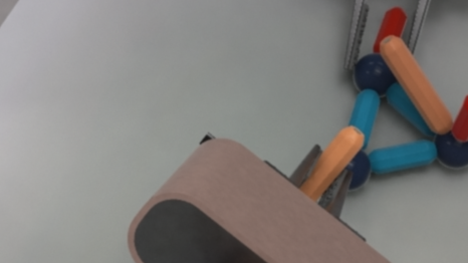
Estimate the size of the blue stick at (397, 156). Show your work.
Physical span ≈ 4.9 cm
Edges: (370, 162), (436, 149)
Apparent span = √((436 - 370)² + (162 - 149)²) = 67 px
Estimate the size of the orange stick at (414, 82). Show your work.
Physical span ≈ 8.5 cm
Edges: (385, 38), (448, 132)
Apparent span = √((448 - 385)² + (132 - 38)²) = 113 px
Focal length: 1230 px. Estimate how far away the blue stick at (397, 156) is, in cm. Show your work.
Depth = focal length · physical span / apparent span = 1230 · 4.9 / 67 = 90.0 cm
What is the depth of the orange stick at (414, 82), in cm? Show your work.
Depth = focal length · physical span / apparent span = 1230 · 8.5 / 113 = 92.5 cm
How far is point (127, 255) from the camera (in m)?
0.88
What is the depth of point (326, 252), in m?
0.67
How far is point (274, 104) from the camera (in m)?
0.94
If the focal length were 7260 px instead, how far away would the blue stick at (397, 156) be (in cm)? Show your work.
Depth = focal length · physical span / apparent span = 7260 · 4.9 / 67 = 531.0 cm
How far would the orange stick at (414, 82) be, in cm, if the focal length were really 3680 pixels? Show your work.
Depth = focal length · physical span / apparent span = 3680 · 8.5 / 113 = 276.8 cm
